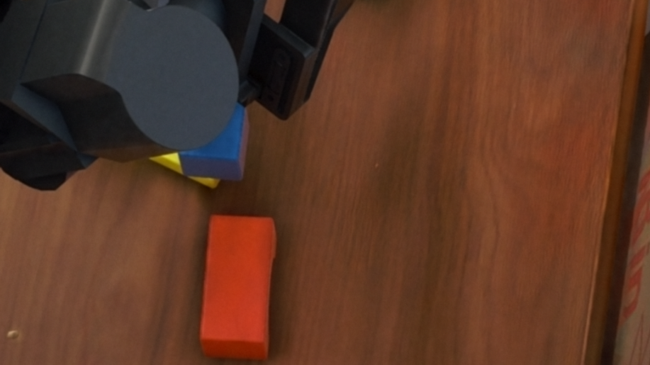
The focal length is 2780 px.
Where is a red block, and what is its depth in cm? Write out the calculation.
Position in the image: (229, 319)
Endpoints: (232, 357), (243, 216)
Size in the image = √((243 − 232)² + (357 − 216)²) = 141 px
True size ≈ 6.5 cm
Depth = focal length × true size ÷ size in the image = 2780 × 6.5 ÷ 141 = 128.2 cm
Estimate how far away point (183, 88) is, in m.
1.079
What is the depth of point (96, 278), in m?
1.306
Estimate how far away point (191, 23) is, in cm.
108.5
